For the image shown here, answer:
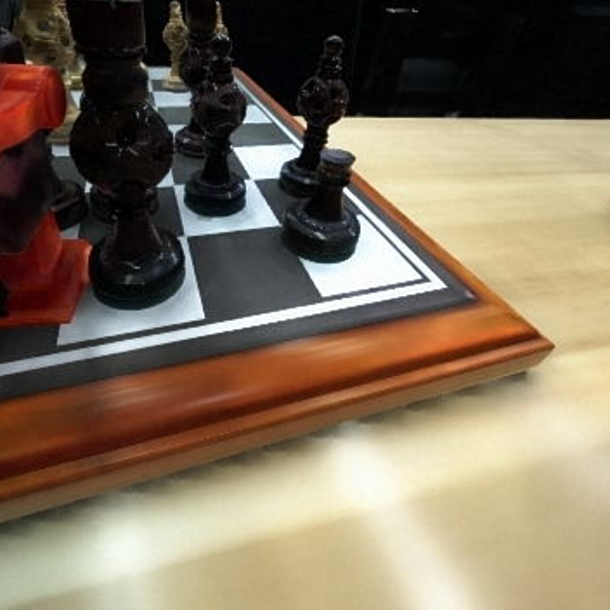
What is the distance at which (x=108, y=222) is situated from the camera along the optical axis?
0.12 meters

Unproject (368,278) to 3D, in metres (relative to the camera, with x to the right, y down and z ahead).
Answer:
(0.019, -0.014, 0.129)

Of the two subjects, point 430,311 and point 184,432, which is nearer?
point 184,432

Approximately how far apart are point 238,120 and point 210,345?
7.8 cm

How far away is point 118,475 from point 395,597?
6.4 centimetres

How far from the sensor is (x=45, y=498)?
0.08 metres

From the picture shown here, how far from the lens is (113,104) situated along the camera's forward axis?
0.195ft

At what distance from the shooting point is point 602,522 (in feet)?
0.40

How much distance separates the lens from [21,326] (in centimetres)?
8.6

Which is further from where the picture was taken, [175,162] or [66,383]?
[175,162]

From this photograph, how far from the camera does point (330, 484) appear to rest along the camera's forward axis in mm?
107

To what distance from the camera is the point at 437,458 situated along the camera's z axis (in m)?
0.12

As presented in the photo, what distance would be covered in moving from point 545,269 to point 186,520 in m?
0.19

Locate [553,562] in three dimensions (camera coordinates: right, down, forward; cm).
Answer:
(5.2, 5.2, 11.1)

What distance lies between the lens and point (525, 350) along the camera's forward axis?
0.431ft

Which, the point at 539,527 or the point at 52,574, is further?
the point at 539,527
